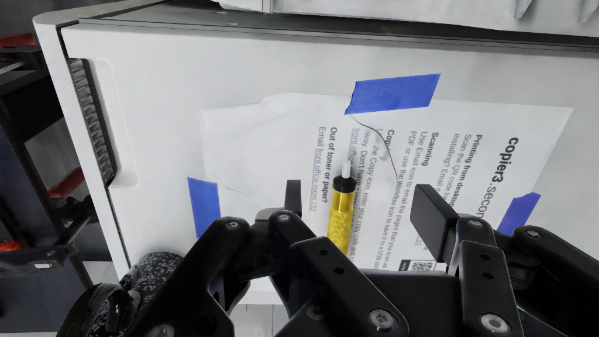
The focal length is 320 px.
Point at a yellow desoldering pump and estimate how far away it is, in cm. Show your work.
Position in the image: (344, 182)
Endpoints: (330, 205), (353, 208)
Apparent size = √((353 − 330)² + (208 − 205)²) = 23 px
Physical size ≈ 1.9 cm
Distance = focal length × physical size / apparent size = 320 × 1.9 / 23 = 26.4 cm
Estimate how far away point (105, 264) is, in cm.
153.7
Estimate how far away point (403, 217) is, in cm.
29.4
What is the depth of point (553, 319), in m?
0.11
